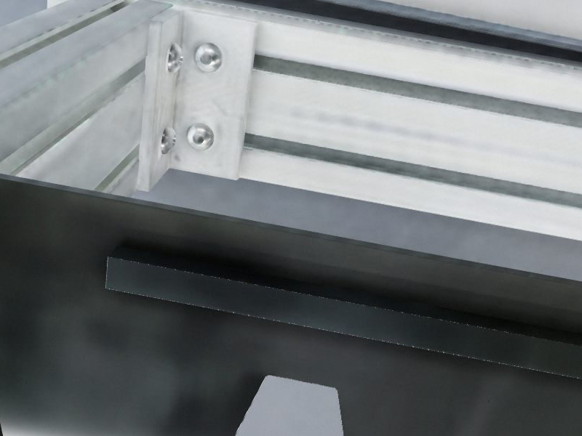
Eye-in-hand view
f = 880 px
(1) Say how far the surface at (31, 268) is from the surface at (484, 169).
Solution: About 26.3 cm
(2) Kindly provide the distance between the surface at (501, 62) and the surface at (530, 355).
Solution: About 23.7 cm
(3) i need the depth for the surface at (482, 105)
Solution: About 41.6 cm
(4) is the surface at (501, 62) further away than 27 cm from cam
Return a boolean.
Solution: True
(5) In this picture, how far from the camera is the surface at (54, 78)?
Solution: About 27.5 cm
(6) distance the surface at (54, 78) and the surface at (195, 275)
Solution: About 11.4 cm
(7) Which of these is closer to the viewer: the surface at (484, 169) or the surface at (31, 268)?
Solution: The surface at (31, 268)
(8) What's the camera depth reading for the surface at (530, 355)?
Solution: About 18.6 cm
